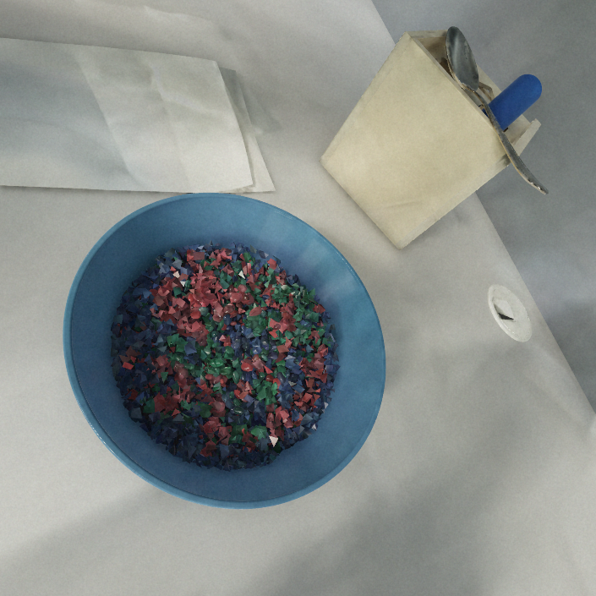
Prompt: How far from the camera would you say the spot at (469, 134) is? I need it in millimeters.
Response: 283 millimetres

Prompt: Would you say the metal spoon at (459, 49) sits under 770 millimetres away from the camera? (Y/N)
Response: Y

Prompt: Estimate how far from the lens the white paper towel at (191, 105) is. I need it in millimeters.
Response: 322 millimetres

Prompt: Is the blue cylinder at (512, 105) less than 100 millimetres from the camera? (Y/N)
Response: N

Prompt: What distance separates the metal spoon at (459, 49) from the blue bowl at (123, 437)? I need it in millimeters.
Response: 428 millimetres

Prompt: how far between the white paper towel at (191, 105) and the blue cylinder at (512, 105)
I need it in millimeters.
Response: 299 millimetres

